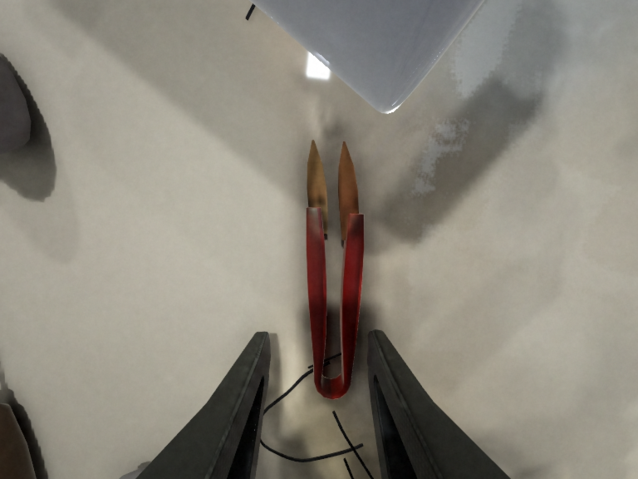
Q1. How far apart, point to point, are the red thread snips at column 349, row 265 and the surface at column 459, row 96?
A1. Roughly 80 millimeters.

Q2. Length of the straight line joining the surface at column 561, row 290 and the surface at column 256, row 167?
A2. Just about 143 millimeters.

Q3. Camera-to-surface at column 199, row 209 range?
A3. It's about 107 millimeters away.

Q4. Who is nearer to the camera, the surface at column 450, row 413 or the red thread snips at column 349, row 265?
A4. The red thread snips at column 349, row 265 sit closer.

Q5. Please compute the straight-line distance between the surface at column 177, row 430 and the surface at column 635, row 441.
A5. Straight line: 223 millimeters.

Q6. distance from camera to the surface at column 177, row 430?
A6. That's 124 millimeters.

Q7. Judging by depth only, is the surface at column 459, row 96 nearer to the viewer than the surface at column 635, row 441?
A7. Yep.

